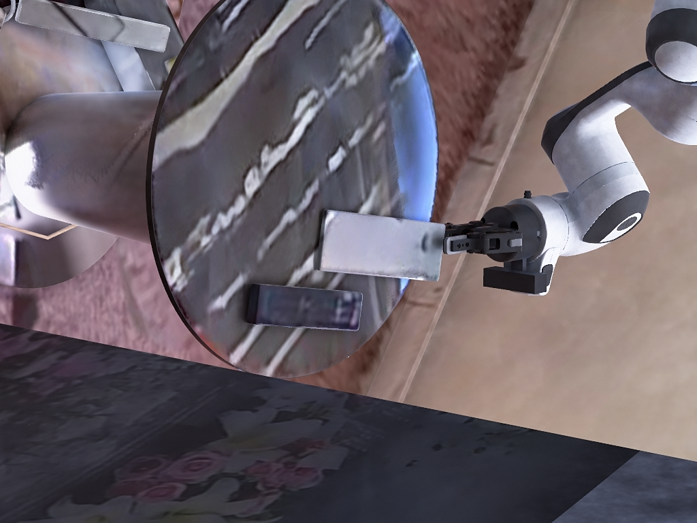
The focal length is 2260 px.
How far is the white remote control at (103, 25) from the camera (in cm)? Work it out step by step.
True size: about 21.2 cm
Opposite edges: (17, 8), (168, 39)
Size in pixels = sqrt((168 - 17)^2 + (39 - 8)^2) = 154 px
Depth = focal length * true size / size in pixels = 2260 * 21.2 / 154 = 311.1 cm
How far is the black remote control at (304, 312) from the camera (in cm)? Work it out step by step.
True size: about 4.8 cm
Opposite edges: (303, 327), (306, 287)
Size in pixels = sqrt((306 - 303)^2 + (327 - 287)^2) = 40 px
Depth = focal length * true size / size in pixels = 2260 * 4.8 / 40 = 271.2 cm
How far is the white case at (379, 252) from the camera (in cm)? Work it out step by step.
True size: about 7.5 cm
Opposite edges: (377, 275), (384, 216)
Size in pixels = sqrt((384 - 377)^2 + (275 - 216)^2) = 59 px
Depth = focal length * true size / size in pixels = 2260 * 7.5 / 59 = 287.3 cm
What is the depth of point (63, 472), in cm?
211.7
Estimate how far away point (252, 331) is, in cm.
269.3
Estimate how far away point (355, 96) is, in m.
2.781
